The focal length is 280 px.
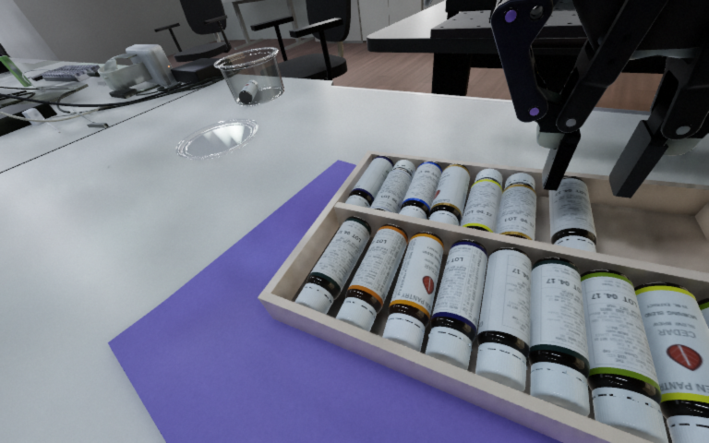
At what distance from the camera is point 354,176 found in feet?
0.816

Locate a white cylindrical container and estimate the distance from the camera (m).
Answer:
(510,290), 0.148 m

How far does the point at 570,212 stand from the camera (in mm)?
183

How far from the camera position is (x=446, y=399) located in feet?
0.461

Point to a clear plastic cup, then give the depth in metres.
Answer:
(252, 88), 0.492 metres

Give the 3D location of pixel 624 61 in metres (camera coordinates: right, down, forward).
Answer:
(0.114, -0.068, 0.117)

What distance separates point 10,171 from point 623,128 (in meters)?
0.874

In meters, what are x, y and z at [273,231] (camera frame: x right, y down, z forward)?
(-0.074, 0.009, 0.252)

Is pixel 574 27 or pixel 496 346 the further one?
pixel 574 27

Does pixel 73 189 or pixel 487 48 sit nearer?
pixel 73 189

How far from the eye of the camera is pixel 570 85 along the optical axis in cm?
15.0

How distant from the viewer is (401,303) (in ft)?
0.502

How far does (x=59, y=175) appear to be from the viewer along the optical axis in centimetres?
41.7

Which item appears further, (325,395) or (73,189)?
(73,189)

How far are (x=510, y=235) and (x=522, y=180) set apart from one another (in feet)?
0.209

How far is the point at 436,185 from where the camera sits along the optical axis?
233 millimetres

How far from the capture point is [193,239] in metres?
0.264

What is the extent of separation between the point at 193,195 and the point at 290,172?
0.115 meters

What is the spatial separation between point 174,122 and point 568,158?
23.80 inches
